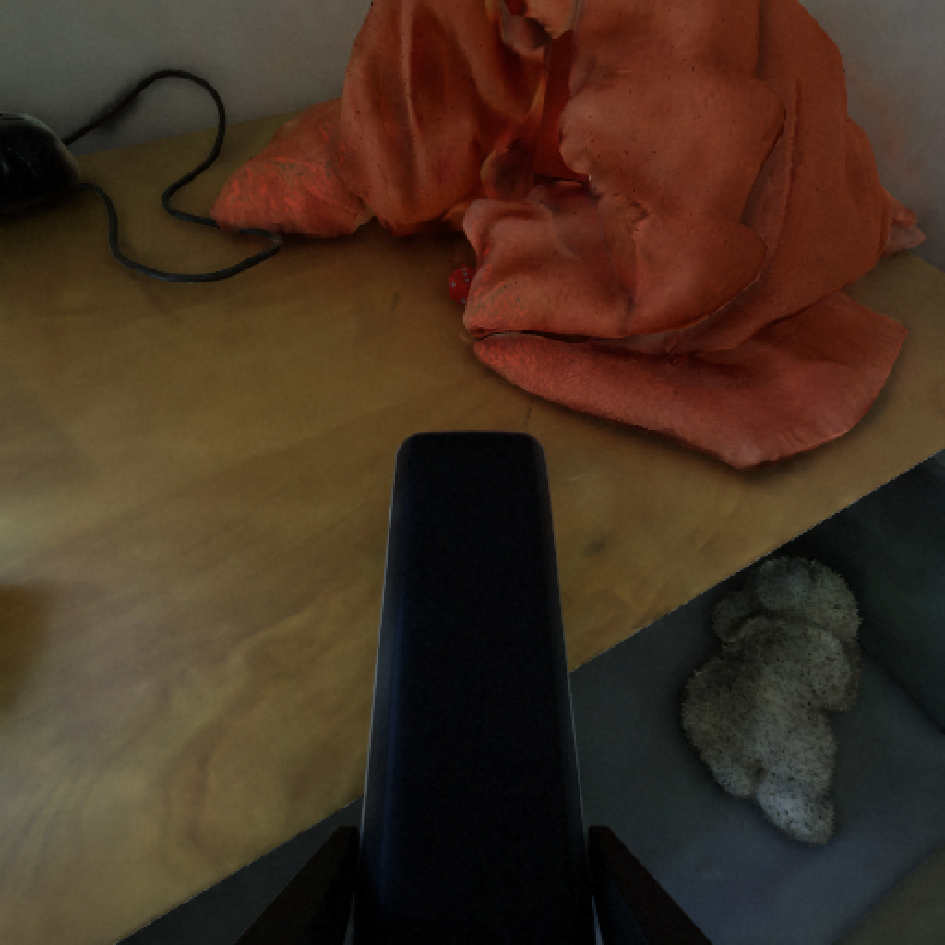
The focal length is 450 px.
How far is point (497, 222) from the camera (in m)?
0.238
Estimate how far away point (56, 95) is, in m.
0.330
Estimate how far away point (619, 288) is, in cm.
22.0
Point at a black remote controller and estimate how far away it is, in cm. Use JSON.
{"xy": [495, 742], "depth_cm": 9.0}
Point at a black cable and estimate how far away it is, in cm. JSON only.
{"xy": [117, 109], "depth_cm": 33.2}
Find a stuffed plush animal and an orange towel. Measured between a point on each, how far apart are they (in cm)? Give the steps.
Stuffed plush animal: pixel (753, 750), depth ≈ 31.1 cm
Orange towel: pixel (713, 168), depth ≈ 19.1 cm
Difference in the image plane ≈ 33.7 cm
Depth difference = 31.1 − 19.1 = 12.0 cm
Straight-line distance = √(difference in the image plane² + depth difference²) = √(33.7² + 12.0²) = 35.8 cm
